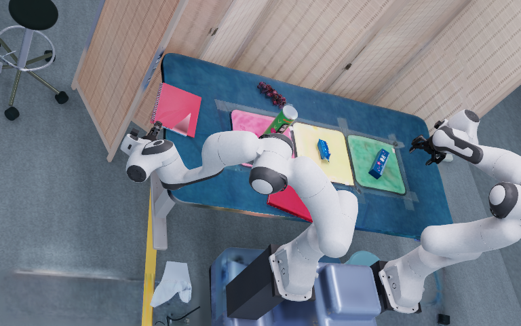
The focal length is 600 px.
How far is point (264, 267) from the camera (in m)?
2.307
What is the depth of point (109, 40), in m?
2.729
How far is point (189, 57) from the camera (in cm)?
261.9
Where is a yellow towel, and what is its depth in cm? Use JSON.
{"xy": [340, 146], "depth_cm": 275.1}
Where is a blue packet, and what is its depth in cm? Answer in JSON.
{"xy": [326, 155], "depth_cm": 261.3}
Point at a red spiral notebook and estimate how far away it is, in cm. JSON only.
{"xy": [180, 114], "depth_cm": 241.5}
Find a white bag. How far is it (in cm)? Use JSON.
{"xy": [178, 281], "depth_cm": 282.9}
